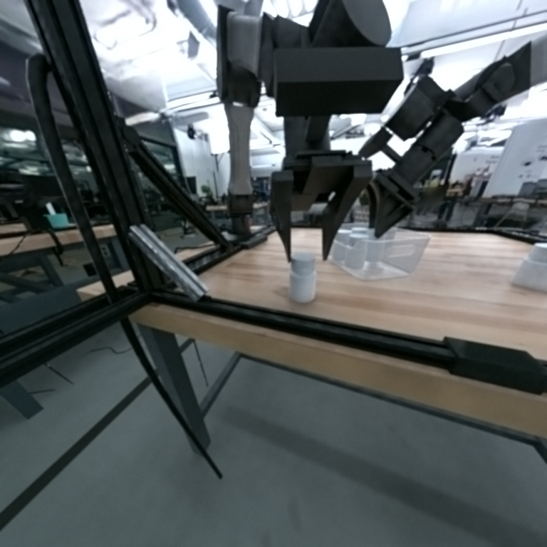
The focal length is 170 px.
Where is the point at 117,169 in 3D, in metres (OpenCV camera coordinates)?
(-0.203, -0.136, 0.224)

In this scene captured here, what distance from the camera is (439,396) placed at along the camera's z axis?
0.554ft

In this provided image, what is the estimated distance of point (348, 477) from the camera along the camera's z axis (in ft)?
1.974

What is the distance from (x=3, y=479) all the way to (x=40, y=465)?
100 millimetres

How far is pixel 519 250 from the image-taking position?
484 mm

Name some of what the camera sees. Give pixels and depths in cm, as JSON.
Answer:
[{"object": "clear plastic basket", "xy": [389, 254], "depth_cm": 40.8}]

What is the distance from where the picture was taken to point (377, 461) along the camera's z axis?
2.088 ft

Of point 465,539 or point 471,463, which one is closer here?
point 465,539

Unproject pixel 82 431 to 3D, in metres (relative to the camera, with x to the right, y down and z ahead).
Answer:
(-0.827, 0.682, 0.745)

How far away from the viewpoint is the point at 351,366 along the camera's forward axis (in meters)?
0.190

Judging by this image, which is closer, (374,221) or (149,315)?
(149,315)

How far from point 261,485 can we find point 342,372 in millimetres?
738

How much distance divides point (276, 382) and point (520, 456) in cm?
94.3

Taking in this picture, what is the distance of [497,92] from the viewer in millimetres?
250

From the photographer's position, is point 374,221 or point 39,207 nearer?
point 374,221

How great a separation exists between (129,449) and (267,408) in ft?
1.840

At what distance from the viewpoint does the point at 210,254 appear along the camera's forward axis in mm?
499

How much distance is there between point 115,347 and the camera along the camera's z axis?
3.815 ft
